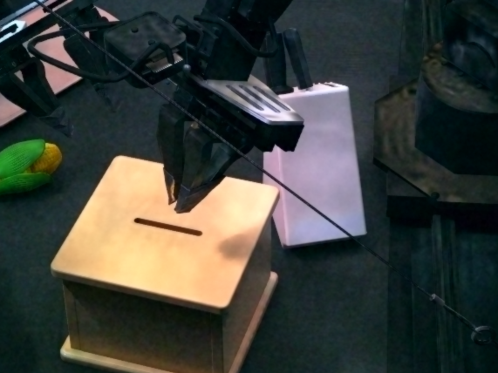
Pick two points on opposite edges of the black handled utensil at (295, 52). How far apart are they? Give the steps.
Real size ~ 5.6 cm
Edges: (288, 27), (306, 87)
Apparent size = sqrt((306 - 288)**2 + (87 - 27)**2) = 63 px
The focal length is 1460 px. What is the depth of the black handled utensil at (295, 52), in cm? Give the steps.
Depth = focal length * real size / apparent size = 1460 * 5.6 / 63 = 129.8 cm
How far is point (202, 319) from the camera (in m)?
1.167
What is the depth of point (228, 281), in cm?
115.9
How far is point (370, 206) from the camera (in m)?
1.391
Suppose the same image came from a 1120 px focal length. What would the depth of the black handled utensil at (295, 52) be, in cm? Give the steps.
Depth = focal length * real size / apparent size = 1120 * 5.6 / 63 = 99.6 cm
